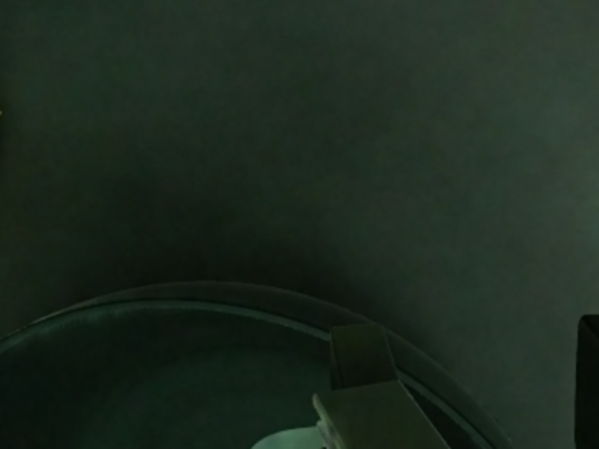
Input: Please determine how far apart point (92, 284) and point (194, 405) are. (in cm) Roughly is fine. Leave out the unit.
Output: 4
Input: How far away from the viewer does point (92, 284) sit (cm)? Roughly is fine. Leave out the unit.
Output: 33
Input: How much distance separates the camera from point (235, 382) (cm)? Roughly is fine. Leave out the unit.
Output: 33
Input: Tell me the distance from the viewpoint to point (0, 77). (in cm) Roughly is fine. Leave out the unit.
Output: 32
Input: Looking at this photo, what's the depth of point (194, 405) (cm)? Roughly is fine. Leave out the unit.
Output: 33
Input: Estimate depth: point (265, 402). (in cm) Roughly is fine. Leave out the unit.
Output: 33
Input: I'd like the distance from the camera to point (309, 266). (in cm) Roughly is fine. Leave out the unit.
Output: 32
Input: Straight-line distance, point (235, 382) to point (352, 269) (cm)? Roughly is fine. Leave out the unit.
Output: 5
